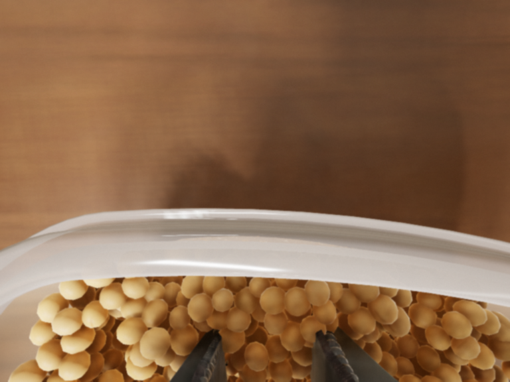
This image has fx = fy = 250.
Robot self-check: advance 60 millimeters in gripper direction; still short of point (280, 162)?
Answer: No
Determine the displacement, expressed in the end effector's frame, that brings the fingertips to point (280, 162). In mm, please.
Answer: It's 9 millimeters right, 53 millimeters up and 46 millimeters forward in the gripper's frame.
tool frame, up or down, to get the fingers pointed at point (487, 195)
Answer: To aim directly at point (487, 195), the end effector must shift, in its own frame, up.
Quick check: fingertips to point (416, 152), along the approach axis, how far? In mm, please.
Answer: 45 millimeters from the fingertips.
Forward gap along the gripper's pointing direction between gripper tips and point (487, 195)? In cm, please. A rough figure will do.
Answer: Still 4 centimeters.
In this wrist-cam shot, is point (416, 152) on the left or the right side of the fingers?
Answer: Should be right.
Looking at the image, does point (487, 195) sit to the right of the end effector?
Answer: Yes
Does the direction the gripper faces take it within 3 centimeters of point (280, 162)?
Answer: No
